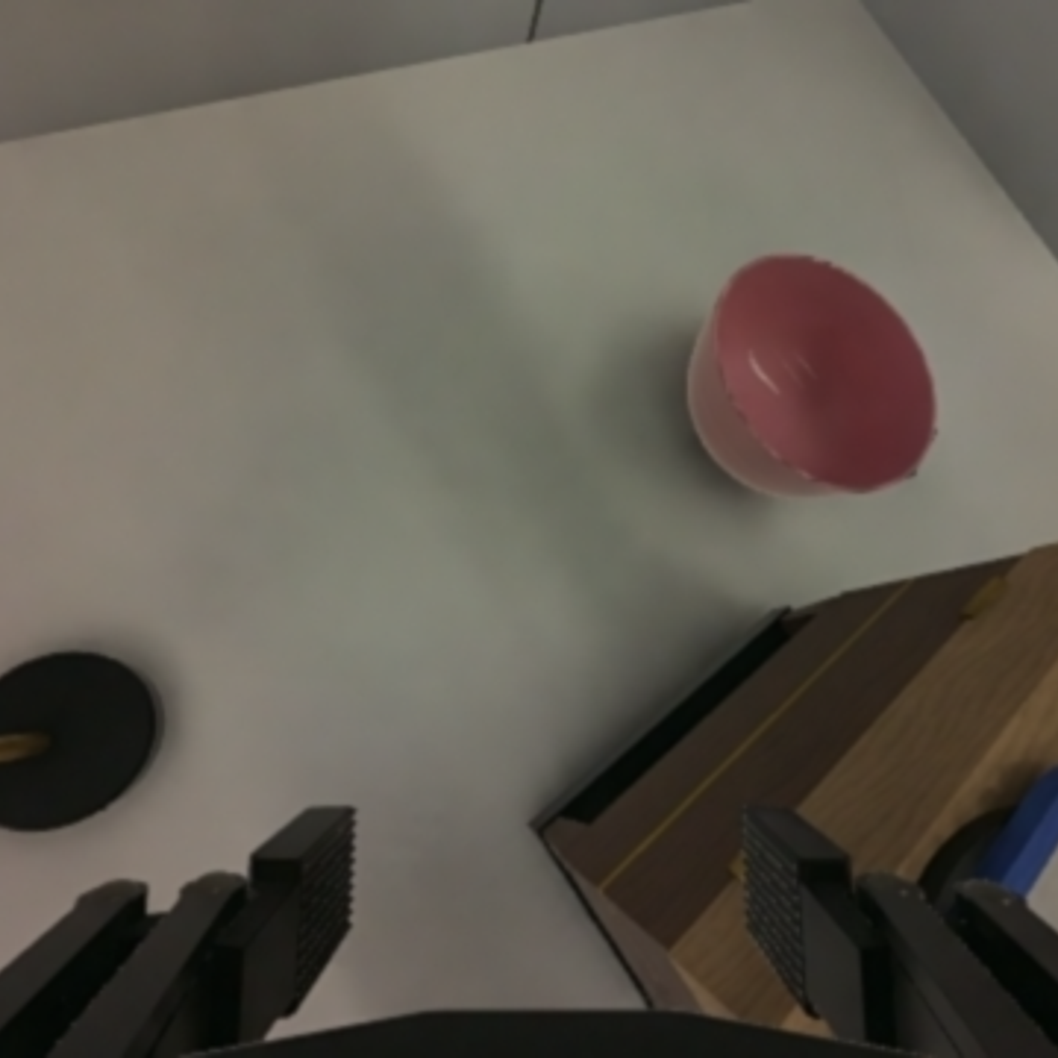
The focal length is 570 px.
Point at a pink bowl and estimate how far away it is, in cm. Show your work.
Pixel: (792, 421)
Endpoints: (688, 376), (930, 376)
Size in pixels = 930 - 688 = 242 px
True size: about 14.9 cm
Distance = focal length * true size / size in pixels = 570 * 14.9 / 242 = 35.1 cm
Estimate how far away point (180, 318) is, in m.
0.31
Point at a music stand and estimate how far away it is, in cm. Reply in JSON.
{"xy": [60, 706], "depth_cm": 23.4}
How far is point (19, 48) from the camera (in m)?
0.29
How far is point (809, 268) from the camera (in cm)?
34.3
